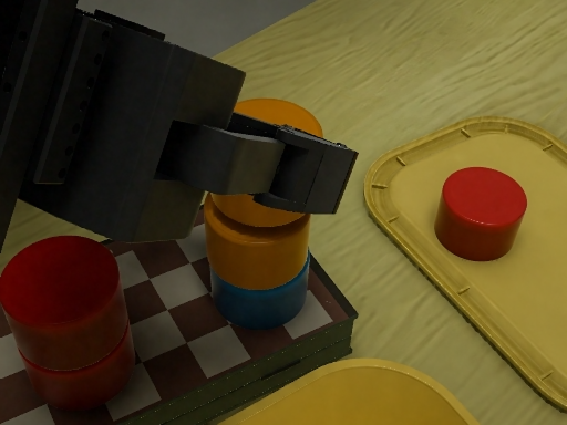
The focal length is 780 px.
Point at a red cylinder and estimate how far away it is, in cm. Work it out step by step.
Location: (468, 220)
Edge pixels: (464, 258), (494, 169)
Size in pixels = √((494 - 464)² + (258 - 169)²) = 94 px
Actual size ≈ 6.3 cm
Distance from the camera = focal length × actual size / size in pixels = 780 × 6.3 / 94 = 52.3 cm
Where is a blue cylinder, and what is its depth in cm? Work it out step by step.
Location: (249, 309)
Edge pixels: (213, 304), (307, 282)
Size in pixels = √((307 - 213)² + (304 - 282)²) = 97 px
Actual size ≈ 5.4 cm
Distance from the camera = focal length × actual size / size in pixels = 780 × 5.4 / 97 = 43.4 cm
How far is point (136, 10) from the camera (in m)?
2.076
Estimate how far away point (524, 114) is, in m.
0.628
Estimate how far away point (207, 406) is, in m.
0.420
